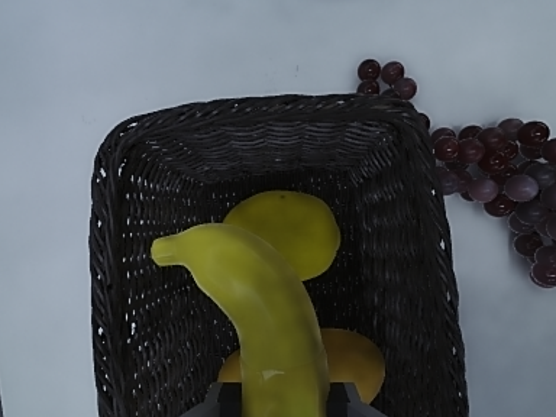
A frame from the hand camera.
What's the camera's distance to the surface at <228, 306> (inches)? Leave out the unit.
=> 4.5
Distance of the surface at <536, 81> relative to the yellow banana at <268, 393> (inches)? Leave out the unit.
=> 12.9
Estimate the distance that separates the surface at <204, 73> and the surface at <132, 86>. Use inches. Leave out the unit.
=> 2.6
From this vantage point, how far off is the yellow banana at <268, 393> (inches)? Leave out the unit.
=> 4.5
Can you measure the surface at <313, 200> to the surface at <228, 306> (inches)? Leave out the unit.
=> 4.4
Now find how far the surface at <191, 35> is from the surface at <80, 291>. Use inches. Leave out the unit.
=> 9.5
From this vantage point, how far off is the surface at <132, 86> (inches)? Leave out the unit.
=> 10.4
Could you check which is nearer to the camera, the surface at <313, 200> or the surface at <80, 291>?
=> surface at <313, 200>
